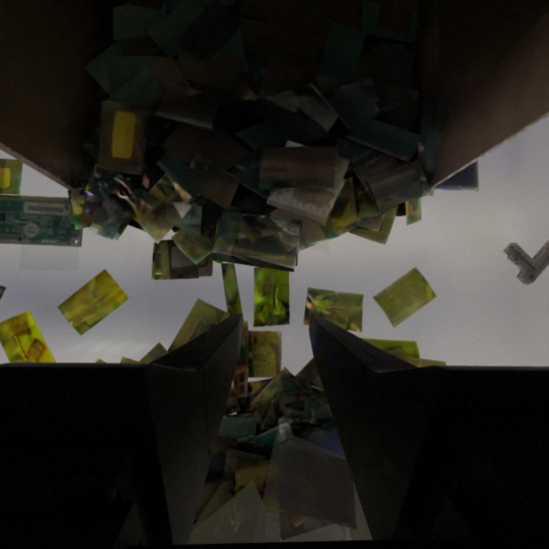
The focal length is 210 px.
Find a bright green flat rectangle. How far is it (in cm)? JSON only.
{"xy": [276, 304], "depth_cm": 15.2}
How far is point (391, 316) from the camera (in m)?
0.155
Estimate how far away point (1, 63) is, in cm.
10.2
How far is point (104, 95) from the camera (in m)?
0.149
